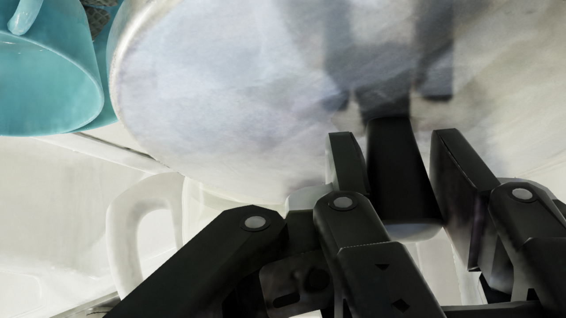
estimated depth of pixel [502, 314] ... 9.9 cm.
estimated depth of pixel [333, 247] ... 11.2 cm.
estimated depth of pixel [285, 104] ... 16.1 cm.
estimated depth of pixel [498, 57] ... 14.6 cm.
estimated depth of pixel [254, 77] ... 15.0 cm.
